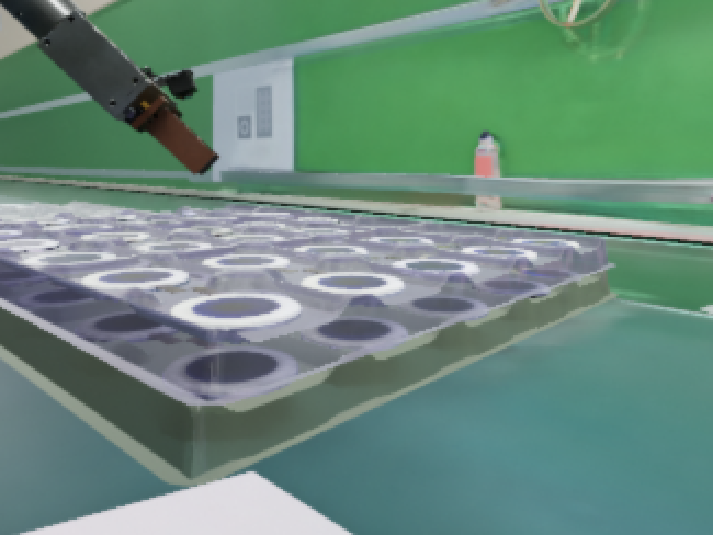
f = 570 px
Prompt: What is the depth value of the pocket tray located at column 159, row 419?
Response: 15.9 centimeters.

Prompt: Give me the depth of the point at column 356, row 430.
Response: 17.7 centimeters.

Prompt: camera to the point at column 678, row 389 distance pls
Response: 21.0 centimeters.

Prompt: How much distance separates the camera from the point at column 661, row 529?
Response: 13.0 centimeters.

